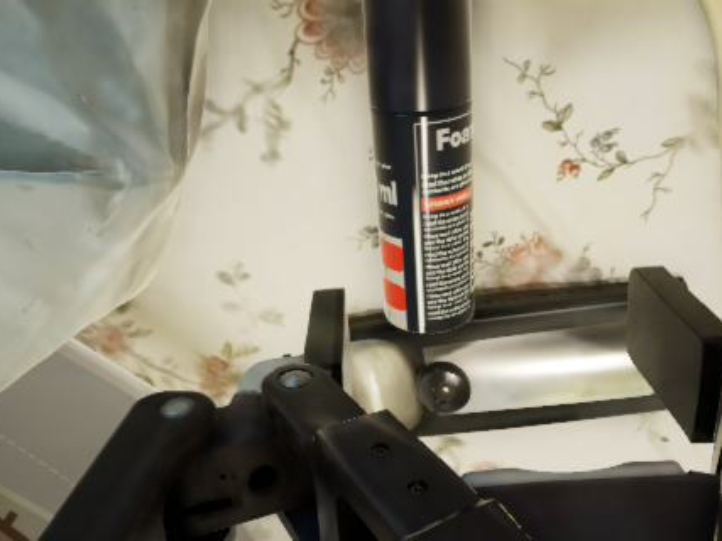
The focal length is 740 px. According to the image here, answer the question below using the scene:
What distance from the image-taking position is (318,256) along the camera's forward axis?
0.299 meters

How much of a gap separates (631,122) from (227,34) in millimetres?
145

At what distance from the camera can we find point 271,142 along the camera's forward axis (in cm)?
28.2

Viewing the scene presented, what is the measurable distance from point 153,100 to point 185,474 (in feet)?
0.431

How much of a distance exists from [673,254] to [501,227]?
0.212 ft

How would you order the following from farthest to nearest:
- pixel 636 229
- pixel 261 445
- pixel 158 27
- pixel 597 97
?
pixel 636 229 > pixel 597 97 > pixel 158 27 > pixel 261 445

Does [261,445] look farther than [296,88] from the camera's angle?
No

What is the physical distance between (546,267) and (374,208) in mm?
72

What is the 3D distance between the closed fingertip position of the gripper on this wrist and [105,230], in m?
0.092

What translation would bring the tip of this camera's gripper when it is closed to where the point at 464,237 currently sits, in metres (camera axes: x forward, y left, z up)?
(0.088, -0.008, 0.020)

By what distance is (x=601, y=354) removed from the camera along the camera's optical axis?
0.286 metres

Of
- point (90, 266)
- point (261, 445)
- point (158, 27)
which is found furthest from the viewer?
point (158, 27)

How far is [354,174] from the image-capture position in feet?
0.923

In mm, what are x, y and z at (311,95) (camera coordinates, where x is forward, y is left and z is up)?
(269, 18, 64)

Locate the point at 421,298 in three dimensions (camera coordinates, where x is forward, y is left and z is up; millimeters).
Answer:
(266, -22, -10)

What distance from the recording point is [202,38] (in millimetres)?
244

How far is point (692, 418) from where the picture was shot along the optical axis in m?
0.135

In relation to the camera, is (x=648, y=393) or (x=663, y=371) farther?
(x=648, y=393)

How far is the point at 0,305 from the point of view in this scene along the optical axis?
168mm

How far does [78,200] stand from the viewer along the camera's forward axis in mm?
174

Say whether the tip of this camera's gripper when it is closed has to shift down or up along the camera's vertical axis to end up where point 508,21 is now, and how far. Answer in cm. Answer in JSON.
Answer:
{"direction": "up", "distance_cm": 9.1}

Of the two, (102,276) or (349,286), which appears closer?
(102,276)

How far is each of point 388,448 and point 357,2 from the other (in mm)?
193

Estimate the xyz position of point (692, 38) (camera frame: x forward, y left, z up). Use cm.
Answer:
(24.1, -10.7, 7.5)

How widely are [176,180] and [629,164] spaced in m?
0.157

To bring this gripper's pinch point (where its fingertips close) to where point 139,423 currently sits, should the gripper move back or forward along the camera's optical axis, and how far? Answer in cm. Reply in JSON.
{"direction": "back", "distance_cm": 6.0}

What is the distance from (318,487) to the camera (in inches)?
4.04
